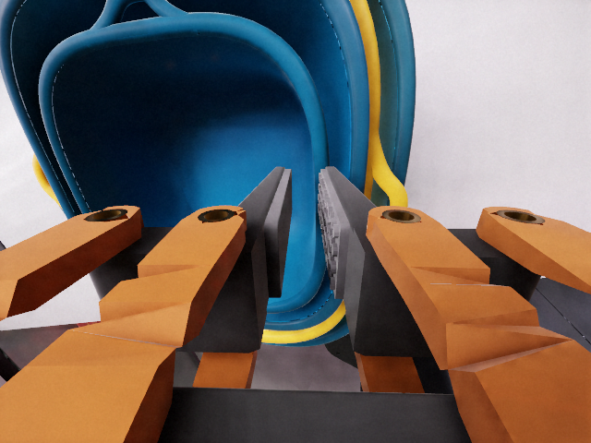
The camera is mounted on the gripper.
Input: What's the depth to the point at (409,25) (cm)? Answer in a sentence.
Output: In camera coordinates, the point at (409,25) has a depth of 9.4cm.
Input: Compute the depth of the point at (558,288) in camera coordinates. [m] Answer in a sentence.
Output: The point at (558,288) sits 0.554m from the camera.
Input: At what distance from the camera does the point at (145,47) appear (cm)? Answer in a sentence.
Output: The depth of the point at (145,47) is 12.1cm.
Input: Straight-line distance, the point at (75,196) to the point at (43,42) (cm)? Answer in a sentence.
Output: As the crow flies, the point at (75,196) to the point at (43,42) is 9.0cm.
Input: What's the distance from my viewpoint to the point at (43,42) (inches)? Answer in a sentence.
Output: In this image, the depth of the point at (43,42) is roughly 5.3in.
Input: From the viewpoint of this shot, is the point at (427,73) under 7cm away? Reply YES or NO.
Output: NO
